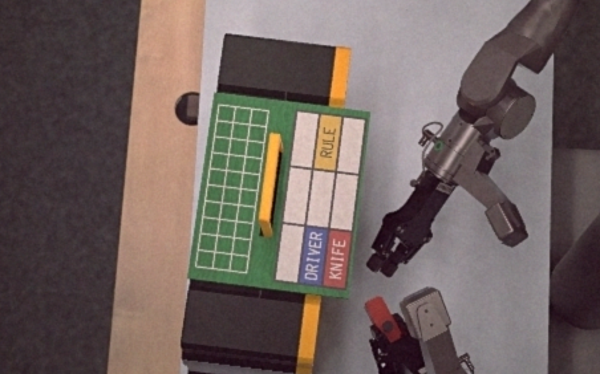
Measured in 3D, the distance from point x=199, y=240 to point x=298, y=45 is 0.3 m.
The camera sees the green rectangular panel seen at x=313, y=178 at a depth of 2.0 m.
Seen from the camera, point x=340, y=68 lies at a depth of 2.0 m.
The z-distance from the camera to point x=535, y=66 is 2.1 m.
The distance of point x=315, y=318 from point x=251, y=167 is about 0.2 m.
The distance from the camera to point x=311, y=330 is 1.9 m.
